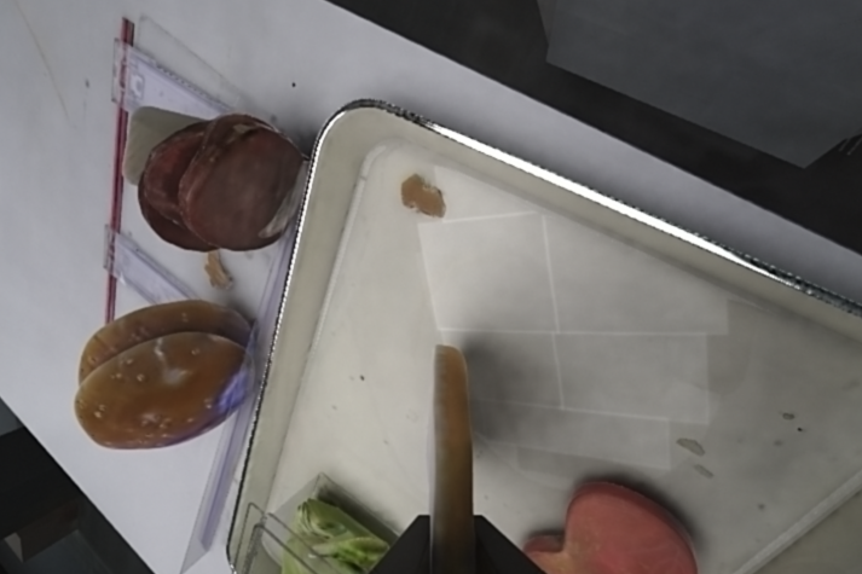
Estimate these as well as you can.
Gripper needs to face the sesame top bun seen at x=169, y=386. What's the shift across and up/down? Use a full sentence.
Answer: Lining the jaws up with the sesame top bun seen at x=169, y=386 requires a translation of 150 millimeters left and 10 millimeters up.
Gripper needs to face the reddish-brown meat patty seen at x=215, y=192. What's the shift across and up/down? Use a full sentence.
Answer: Lining the jaws up with the reddish-brown meat patty seen at x=215, y=192 requires a translation of 101 millimeters left and 110 millimeters up.
Gripper needs to face the meat patty seen at x=165, y=157. What's the shift across and up/down? Use a full sentence.
Answer: Lining the jaws up with the meat patty seen at x=165, y=157 requires a translation of 118 millimeters left and 124 millimeters up.
Gripper needs to face the clear plastic holder seen at x=158, y=92. What's the shift across and up/down? Use a full sentence.
Answer: Lining the jaws up with the clear plastic holder seen at x=158, y=92 requires a translation of 178 millimeters left and 181 millimeters up.
What's the forward offset of the sesame top bun seen at x=169, y=386 from the fingertips along the tool axis? Use a full sentence.
Answer: Counting only the direction the gripper points, the sesame top bun seen at x=169, y=386 is ahead of the jaw tips by 89 millimeters.
Along the gripper's forward direction, how far do the fingertips have left to the meat patty seen at x=165, y=157? Use a full sentence.
Answer: The remaining forward travel before the fingers are even with the meat patty seen at x=165, y=157 is 57 millimeters.
